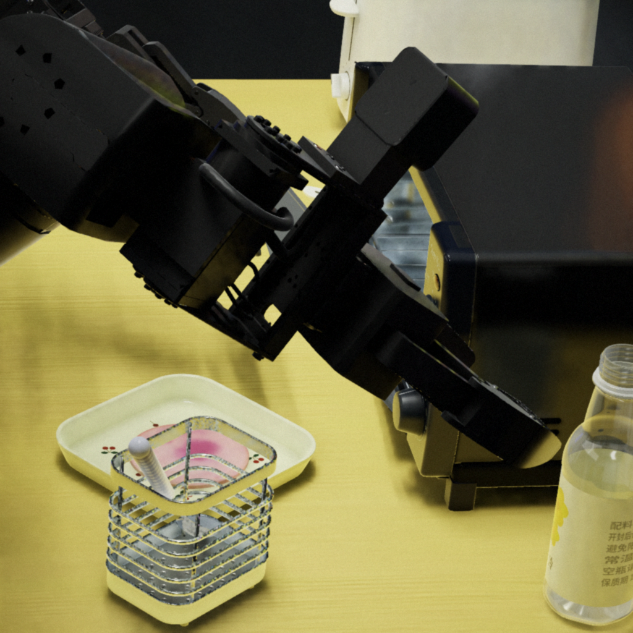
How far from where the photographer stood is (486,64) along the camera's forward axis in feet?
6.712

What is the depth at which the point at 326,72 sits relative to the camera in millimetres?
2833

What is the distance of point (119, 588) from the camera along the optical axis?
5.505ft

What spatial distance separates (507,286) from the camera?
5.730ft

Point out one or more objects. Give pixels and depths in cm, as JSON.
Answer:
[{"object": "silver wire utensil basket", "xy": [182, 567], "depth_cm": 163.7}]

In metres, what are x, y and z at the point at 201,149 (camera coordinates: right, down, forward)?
(-0.057, -0.083, 1.258)

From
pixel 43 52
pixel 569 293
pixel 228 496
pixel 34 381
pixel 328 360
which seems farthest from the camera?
pixel 34 381

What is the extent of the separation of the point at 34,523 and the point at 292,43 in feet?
3.841

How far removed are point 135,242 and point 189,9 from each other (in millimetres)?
1647

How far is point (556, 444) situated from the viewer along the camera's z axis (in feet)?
4.450

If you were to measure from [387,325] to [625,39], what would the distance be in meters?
1.336

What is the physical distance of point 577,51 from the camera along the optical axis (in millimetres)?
2342

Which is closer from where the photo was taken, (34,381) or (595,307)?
(595,307)

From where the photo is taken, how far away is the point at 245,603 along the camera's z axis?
66.95 inches

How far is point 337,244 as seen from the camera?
1.275 m

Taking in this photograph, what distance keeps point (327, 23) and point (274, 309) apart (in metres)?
0.802

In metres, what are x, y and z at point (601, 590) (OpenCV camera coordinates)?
(0.191, 0.184, 1.689)

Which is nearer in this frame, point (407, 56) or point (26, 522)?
point (407, 56)
